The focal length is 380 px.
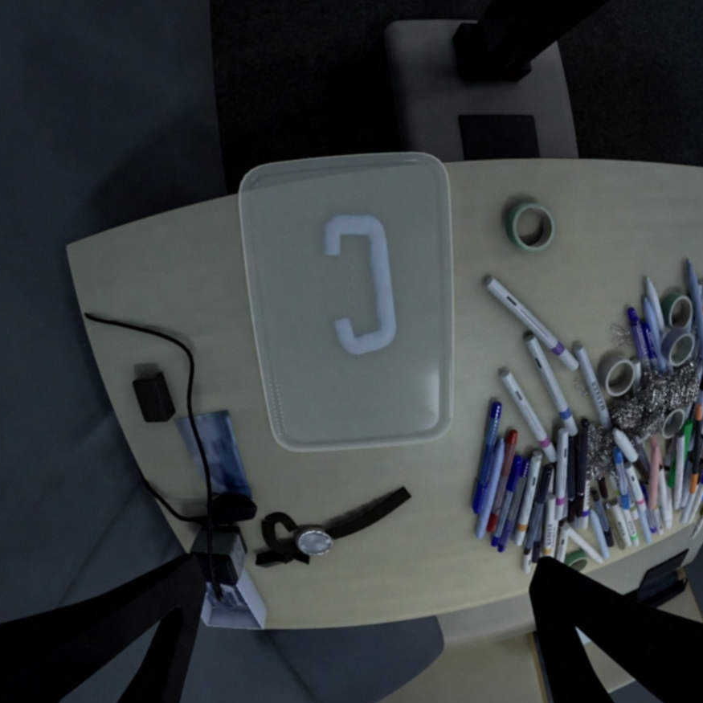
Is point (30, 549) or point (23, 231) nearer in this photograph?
point (30, 549)

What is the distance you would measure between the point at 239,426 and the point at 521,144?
0.867 meters

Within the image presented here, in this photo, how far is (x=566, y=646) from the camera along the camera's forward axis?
6.2cm

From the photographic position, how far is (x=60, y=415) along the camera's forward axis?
13.23 inches

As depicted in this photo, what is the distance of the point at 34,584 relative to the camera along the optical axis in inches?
9.04

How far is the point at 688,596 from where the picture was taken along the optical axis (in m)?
0.948

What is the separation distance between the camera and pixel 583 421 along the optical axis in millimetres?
372

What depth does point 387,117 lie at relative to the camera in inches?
36.66

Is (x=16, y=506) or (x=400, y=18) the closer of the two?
(x=16, y=506)

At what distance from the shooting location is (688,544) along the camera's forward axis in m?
0.957

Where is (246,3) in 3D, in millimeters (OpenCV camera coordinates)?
(-341, -1047, 797)

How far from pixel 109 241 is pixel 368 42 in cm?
98.2

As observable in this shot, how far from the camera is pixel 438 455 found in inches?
15.32

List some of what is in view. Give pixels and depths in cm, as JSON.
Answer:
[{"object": "wristwatch", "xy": [308, 540], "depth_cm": 41.4}, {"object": "black pen", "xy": [583, 447], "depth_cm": 35.9}, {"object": "translucent box lid", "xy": [387, 255], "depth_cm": 31.6}, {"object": "tape roll", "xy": [627, 367], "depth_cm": 34.9}]

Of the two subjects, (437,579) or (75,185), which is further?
(437,579)

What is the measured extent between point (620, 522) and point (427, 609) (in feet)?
1.041

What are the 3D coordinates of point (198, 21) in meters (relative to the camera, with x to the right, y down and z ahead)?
(-0.444, -0.909, 0.731)

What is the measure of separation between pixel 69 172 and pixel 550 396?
0.634m
